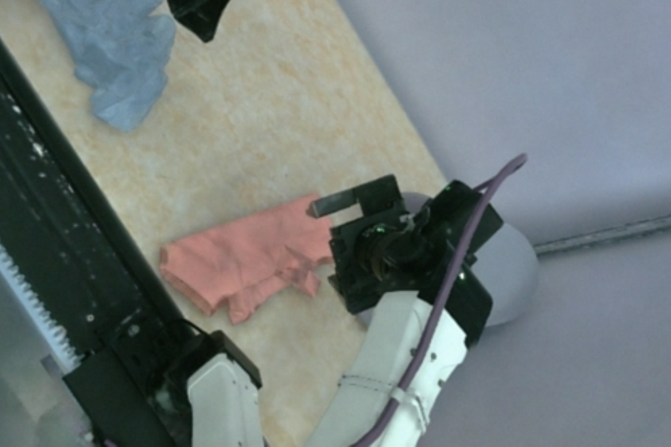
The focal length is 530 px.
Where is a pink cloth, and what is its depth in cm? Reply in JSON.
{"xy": [231, 276], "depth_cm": 79.0}
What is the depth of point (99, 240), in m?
0.717
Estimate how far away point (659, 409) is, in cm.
62.6
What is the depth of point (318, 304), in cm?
89.7
